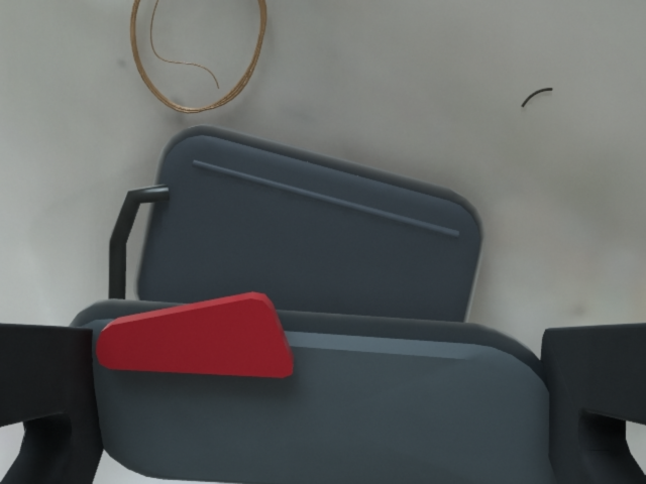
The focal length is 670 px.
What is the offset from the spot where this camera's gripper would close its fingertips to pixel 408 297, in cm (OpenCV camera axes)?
(1.6, -0.8, 3.3)

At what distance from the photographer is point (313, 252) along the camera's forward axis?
0.12m

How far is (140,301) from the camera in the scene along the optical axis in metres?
0.09

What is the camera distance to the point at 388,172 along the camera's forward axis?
5.13 inches

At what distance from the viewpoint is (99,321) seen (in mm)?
87

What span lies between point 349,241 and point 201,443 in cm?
4.9

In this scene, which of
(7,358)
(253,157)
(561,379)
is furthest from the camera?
(253,157)

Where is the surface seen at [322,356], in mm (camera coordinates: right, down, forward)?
(0, 15, 87)

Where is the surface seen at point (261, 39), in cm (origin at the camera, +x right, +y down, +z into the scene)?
(-1.2, -3.9, 12.9)

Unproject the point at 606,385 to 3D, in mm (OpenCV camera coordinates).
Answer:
(31, 16, 72)

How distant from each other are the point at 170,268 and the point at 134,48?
43mm

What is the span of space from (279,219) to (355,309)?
0.075ft

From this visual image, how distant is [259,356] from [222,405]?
1.0 cm

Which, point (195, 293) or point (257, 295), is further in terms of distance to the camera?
point (195, 293)

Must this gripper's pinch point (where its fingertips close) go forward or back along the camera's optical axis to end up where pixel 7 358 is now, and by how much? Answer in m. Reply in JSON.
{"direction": "back", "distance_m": 0.030}

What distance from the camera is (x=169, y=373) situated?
0.285 ft

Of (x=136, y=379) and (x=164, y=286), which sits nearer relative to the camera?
(x=136, y=379)

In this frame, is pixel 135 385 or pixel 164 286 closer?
pixel 135 385

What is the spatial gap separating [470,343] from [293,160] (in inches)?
2.01

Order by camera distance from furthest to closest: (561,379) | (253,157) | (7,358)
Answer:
(253,157), (561,379), (7,358)

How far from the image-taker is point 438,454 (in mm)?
90

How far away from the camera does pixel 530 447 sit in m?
0.09

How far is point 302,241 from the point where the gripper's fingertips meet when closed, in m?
0.04

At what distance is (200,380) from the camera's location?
87 millimetres

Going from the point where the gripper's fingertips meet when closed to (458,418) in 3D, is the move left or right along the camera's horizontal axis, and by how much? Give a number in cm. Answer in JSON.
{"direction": "right", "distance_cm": 1.8}

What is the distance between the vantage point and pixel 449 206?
12.4 cm
